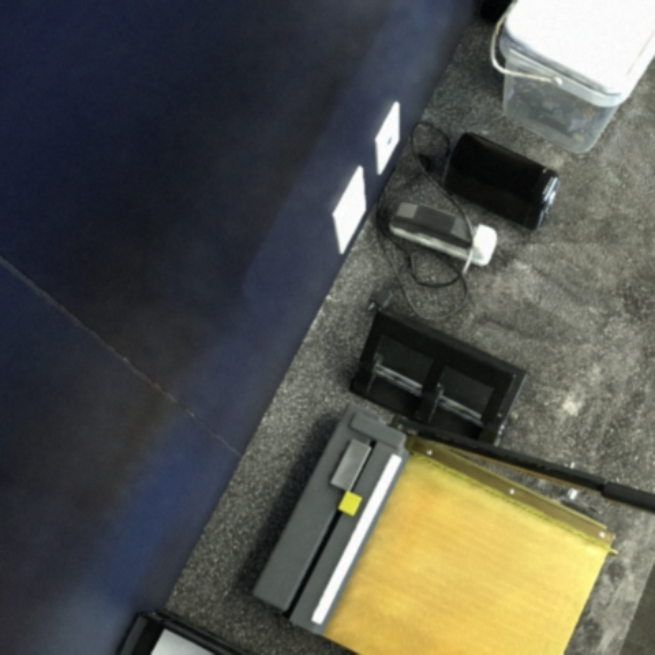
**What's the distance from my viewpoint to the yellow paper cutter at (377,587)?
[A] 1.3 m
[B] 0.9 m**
[A]

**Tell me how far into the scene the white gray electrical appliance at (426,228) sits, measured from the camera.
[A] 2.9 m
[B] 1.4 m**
[B]

